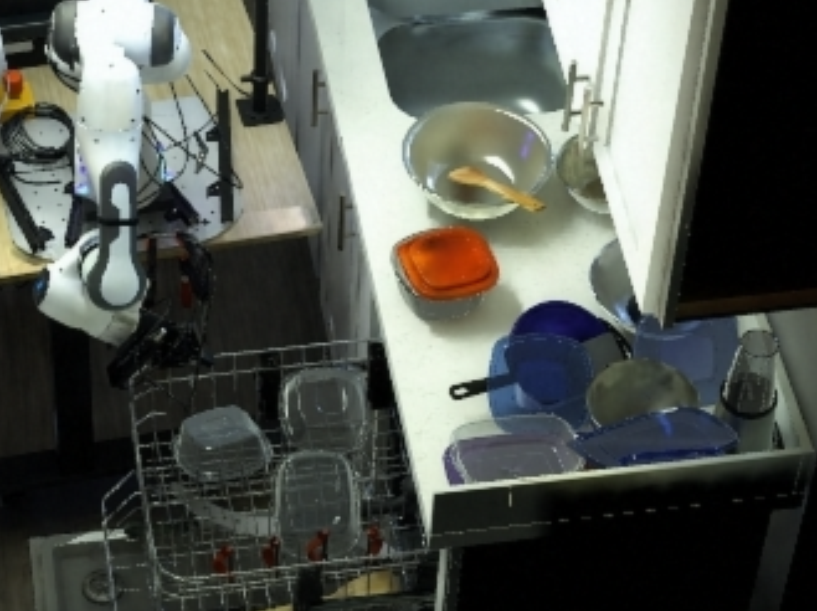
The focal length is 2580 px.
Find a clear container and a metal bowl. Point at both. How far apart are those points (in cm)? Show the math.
Clear container: at (331, 416), depth ≈ 477.0 cm
Metal bowl: at (485, 147), depth ≈ 491.0 cm
Gap across the image ≈ 57.7 cm
Depth gap = 491.0 - 477.0 = 14.0 cm
Straight-line distance = √(gap across the image² + depth gap²) = √(57.7² + 14.0²) = 59.4 cm
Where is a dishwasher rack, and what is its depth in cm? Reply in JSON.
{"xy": [425, 577], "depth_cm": 455.7}
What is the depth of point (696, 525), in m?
4.529
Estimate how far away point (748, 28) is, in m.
3.628
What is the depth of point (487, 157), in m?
4.908
